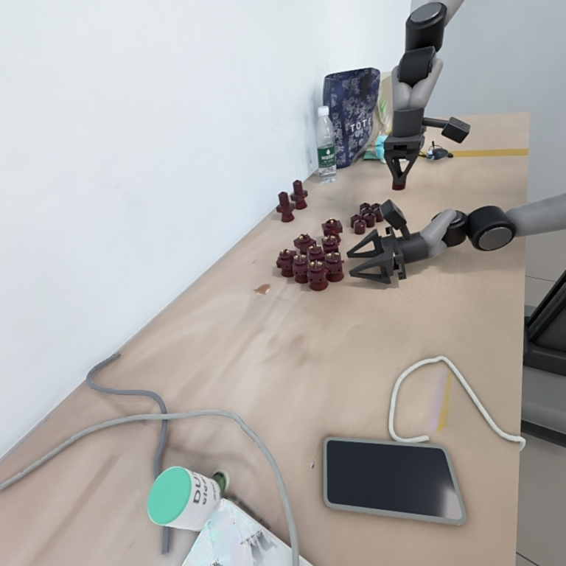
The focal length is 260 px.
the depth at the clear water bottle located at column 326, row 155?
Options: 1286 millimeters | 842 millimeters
842 millimeters
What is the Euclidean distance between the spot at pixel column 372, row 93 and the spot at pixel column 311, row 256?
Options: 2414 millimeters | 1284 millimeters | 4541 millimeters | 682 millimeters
682 millimeters
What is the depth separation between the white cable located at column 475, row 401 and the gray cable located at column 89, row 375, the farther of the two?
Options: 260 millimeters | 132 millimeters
132 millimeters
